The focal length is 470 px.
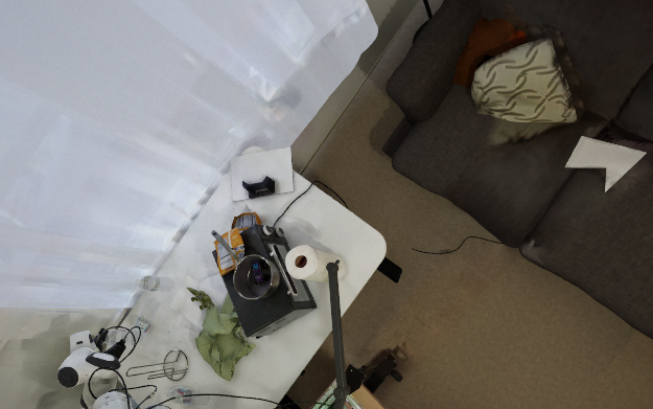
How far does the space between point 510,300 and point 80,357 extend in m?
1.831

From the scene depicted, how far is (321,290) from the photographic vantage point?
1833 mm

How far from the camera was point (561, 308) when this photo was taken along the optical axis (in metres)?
2.187

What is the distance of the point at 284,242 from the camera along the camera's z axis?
6.199 ft

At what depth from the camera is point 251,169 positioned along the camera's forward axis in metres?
2.054

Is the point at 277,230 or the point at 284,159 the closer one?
the point at 277,230

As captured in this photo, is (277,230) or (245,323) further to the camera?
(277,230)

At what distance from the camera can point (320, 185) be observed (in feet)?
9.038

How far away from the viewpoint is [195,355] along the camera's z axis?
77.58 inches

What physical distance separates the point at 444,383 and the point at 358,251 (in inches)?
37.53

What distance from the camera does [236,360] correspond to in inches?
74.44

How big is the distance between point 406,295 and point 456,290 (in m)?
0.248

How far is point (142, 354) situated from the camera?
81.33 inches

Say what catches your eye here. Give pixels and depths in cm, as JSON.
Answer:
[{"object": "green cloth", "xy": [219, 342], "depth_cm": 188.0}, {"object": "black plastic bracket", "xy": [265, 184], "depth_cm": 198.7}, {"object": "steel saucepan", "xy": [243, 277], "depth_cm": 170.5}, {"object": "white board", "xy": [272, 164], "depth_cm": 202.1}, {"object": "water bottle", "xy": [152, 308], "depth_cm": 203.3}, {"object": "green dinosaur", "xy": [205, 297], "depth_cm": 195.6}]

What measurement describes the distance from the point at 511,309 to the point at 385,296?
61.7 centimetres

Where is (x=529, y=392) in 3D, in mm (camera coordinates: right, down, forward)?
(923, 856, 2164)

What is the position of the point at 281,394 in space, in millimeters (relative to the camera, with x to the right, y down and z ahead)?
(-171, 723, 1803)

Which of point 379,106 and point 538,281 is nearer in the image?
point 538,281
